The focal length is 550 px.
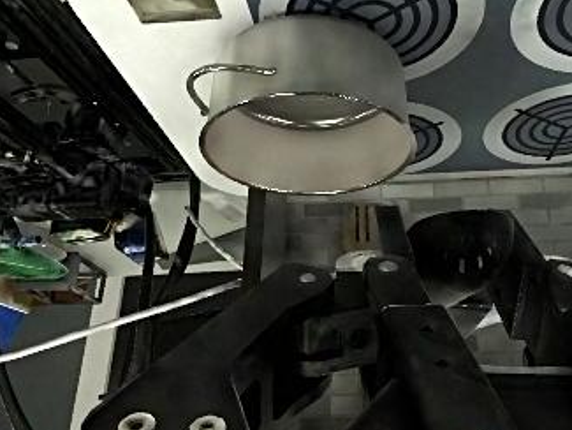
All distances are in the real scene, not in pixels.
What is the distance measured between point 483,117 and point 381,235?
0.262m

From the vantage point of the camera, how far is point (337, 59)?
0.874 feet

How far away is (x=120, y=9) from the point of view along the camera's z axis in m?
0.289

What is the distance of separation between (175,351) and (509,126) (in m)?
0.345

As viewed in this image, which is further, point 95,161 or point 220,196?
point 220,196

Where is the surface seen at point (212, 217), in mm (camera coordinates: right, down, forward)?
(-88, 2, 690)

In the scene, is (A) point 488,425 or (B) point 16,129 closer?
(A) point 488,425

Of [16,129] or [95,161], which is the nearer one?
[16,129]

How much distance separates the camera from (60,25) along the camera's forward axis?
0.368 m

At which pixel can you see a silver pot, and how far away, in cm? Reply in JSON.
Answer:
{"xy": [331, 74], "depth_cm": 26.2}

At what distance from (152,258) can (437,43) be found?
0.952ft

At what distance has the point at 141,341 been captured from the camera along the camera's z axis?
16.91 inches

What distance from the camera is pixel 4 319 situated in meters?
0.890

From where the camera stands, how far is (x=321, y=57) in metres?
0.265

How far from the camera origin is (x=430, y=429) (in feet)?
0.244

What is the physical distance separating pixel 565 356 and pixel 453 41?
238mm

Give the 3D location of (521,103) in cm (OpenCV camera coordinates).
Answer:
(15.7, -7.4, 35.2)

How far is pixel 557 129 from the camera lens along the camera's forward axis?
15.00 inches
